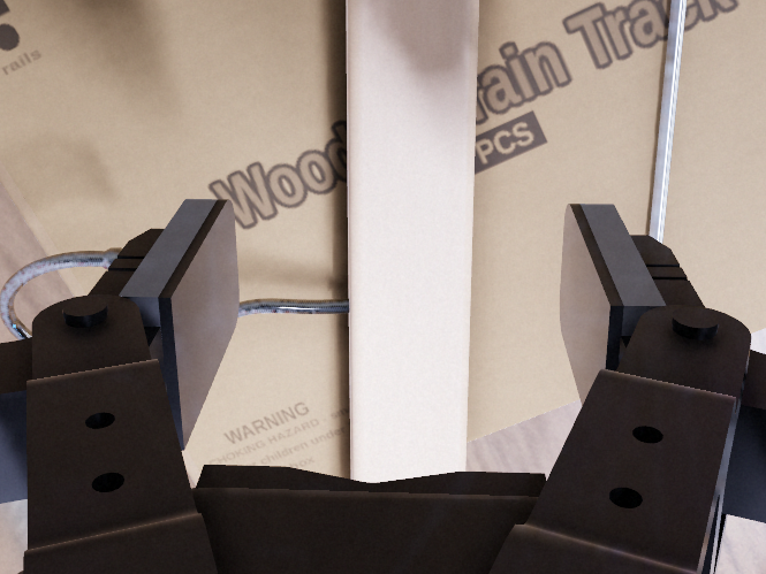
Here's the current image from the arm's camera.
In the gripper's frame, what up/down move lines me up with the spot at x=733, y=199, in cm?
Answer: 1.0cm down.
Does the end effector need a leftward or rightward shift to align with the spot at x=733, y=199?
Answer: Right.
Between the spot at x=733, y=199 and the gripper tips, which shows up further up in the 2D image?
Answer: The spot at x=733, y=199.
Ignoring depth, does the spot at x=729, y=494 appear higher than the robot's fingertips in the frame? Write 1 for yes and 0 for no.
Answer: 0.
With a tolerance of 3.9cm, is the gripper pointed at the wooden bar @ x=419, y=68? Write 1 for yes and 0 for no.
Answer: 1
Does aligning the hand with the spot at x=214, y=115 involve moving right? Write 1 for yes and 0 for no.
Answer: 0
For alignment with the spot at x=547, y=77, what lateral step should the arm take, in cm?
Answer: 2.9cm to the right.
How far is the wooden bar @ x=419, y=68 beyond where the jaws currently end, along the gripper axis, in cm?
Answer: 4.6cm.
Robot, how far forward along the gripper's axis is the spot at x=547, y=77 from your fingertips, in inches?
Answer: 2.4in.
